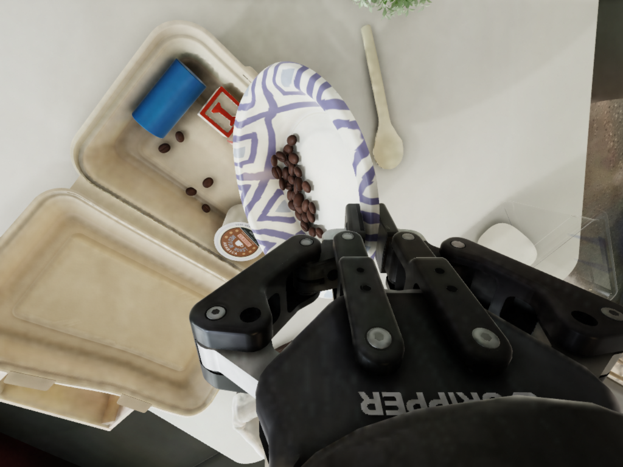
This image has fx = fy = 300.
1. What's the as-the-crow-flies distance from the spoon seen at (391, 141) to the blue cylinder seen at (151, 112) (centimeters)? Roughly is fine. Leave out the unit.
25
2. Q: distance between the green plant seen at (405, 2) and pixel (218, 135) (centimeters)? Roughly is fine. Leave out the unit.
19
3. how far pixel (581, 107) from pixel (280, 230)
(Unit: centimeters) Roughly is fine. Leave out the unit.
46
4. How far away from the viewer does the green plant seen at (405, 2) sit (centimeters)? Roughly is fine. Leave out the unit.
22
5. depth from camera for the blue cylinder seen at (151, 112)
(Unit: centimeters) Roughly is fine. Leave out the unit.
25
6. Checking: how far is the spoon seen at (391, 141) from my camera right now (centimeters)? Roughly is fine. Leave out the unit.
35
